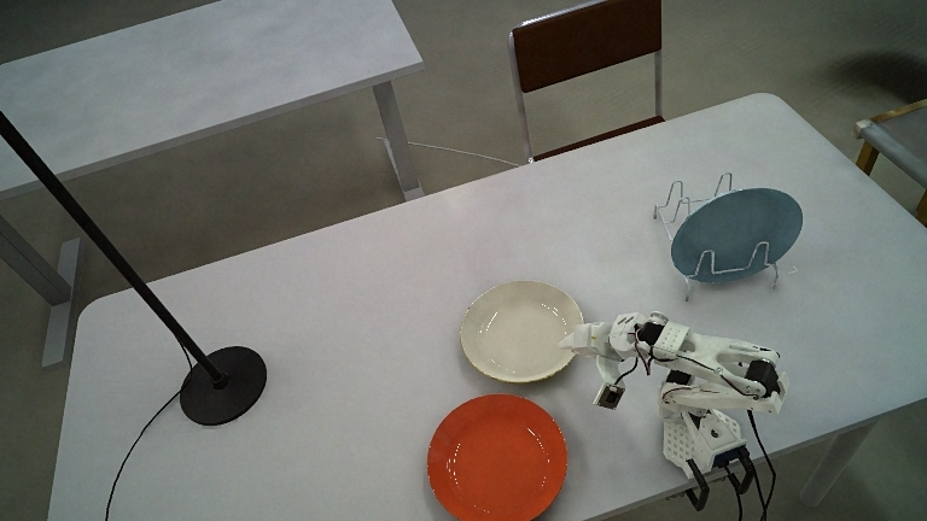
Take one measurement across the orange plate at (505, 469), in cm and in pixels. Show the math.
True span ≈ 19.9 cm
Edge pixels: (427, 457), (567, 457)
Span in pixels = 567 - 427 = 140 px
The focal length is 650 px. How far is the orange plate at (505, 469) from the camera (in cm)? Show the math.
Distance from the camera = focal length · true span / span in pixels = 650 · 19.9 / 140 = 92.4 cm
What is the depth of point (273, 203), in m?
2.507
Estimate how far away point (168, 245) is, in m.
2.439
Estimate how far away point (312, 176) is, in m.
2.577
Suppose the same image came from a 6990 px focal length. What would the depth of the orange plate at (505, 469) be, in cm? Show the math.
Distance from the camera = focal length · true span / span in pixels = 6990 · 19.9 / 140 = 993.6 cm
